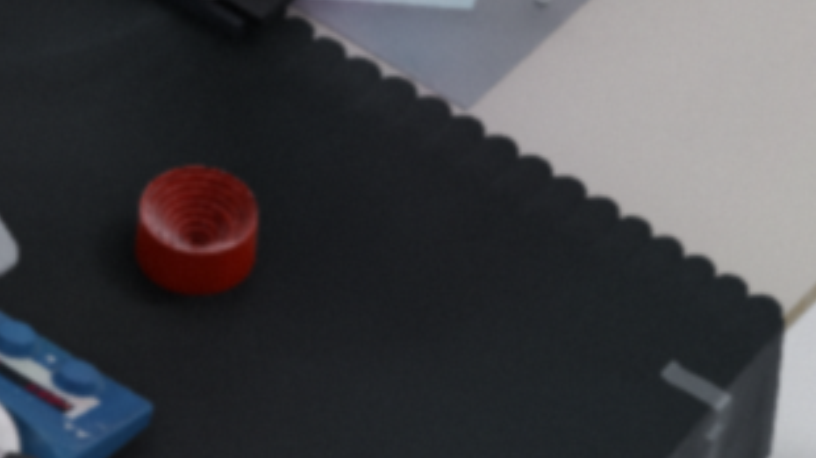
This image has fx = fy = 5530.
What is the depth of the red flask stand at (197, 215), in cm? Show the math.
True span ≈ 11.0 cm
Edges: (191, 294), (201, 166)
Span in the image = sqrt((201 - 191)^2 + (294 - 166)^2) = 128 px
Depth = focal length * true span / span in the image = 5530 * 11.0 / 128 = 475.2 cm
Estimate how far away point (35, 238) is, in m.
4.472
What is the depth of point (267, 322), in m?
4.438
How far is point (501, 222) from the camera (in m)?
4.534
